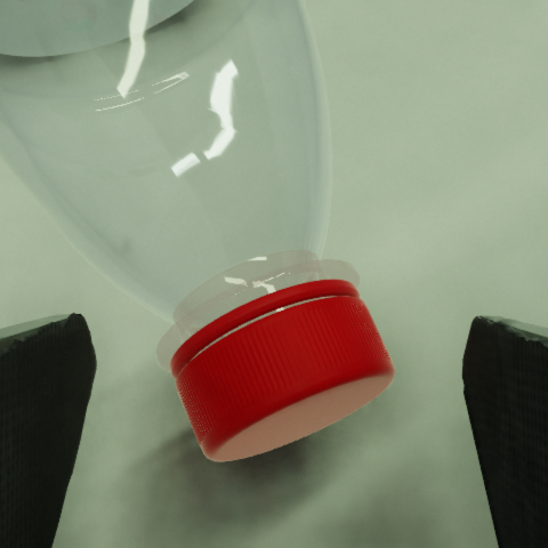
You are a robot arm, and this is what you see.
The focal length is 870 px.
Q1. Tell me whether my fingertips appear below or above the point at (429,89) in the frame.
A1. Below.

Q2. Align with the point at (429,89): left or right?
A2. Right.

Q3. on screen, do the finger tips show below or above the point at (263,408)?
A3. Above.

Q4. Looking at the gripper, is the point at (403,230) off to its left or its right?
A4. Right.

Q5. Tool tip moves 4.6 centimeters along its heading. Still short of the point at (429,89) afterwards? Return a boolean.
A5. True

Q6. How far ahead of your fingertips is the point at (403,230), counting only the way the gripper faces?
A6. 6 centimeters.

